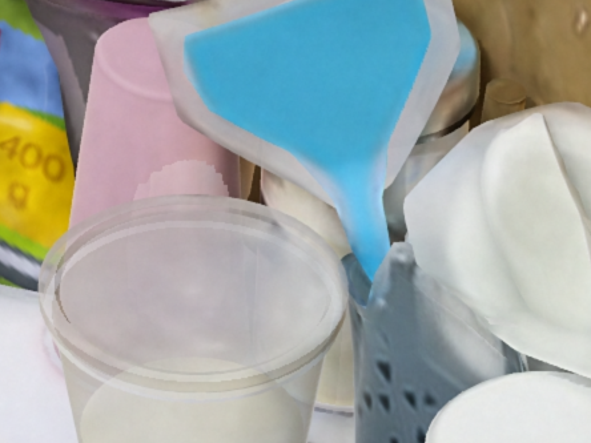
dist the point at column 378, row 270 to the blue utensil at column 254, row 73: 0.11m.
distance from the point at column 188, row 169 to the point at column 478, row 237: 0.19m.
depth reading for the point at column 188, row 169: 2.00m.
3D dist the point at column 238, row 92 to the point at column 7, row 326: 0.18m.
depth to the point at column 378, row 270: 1.89m.
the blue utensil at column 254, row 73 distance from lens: 1.96m.
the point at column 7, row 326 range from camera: 2.08m.
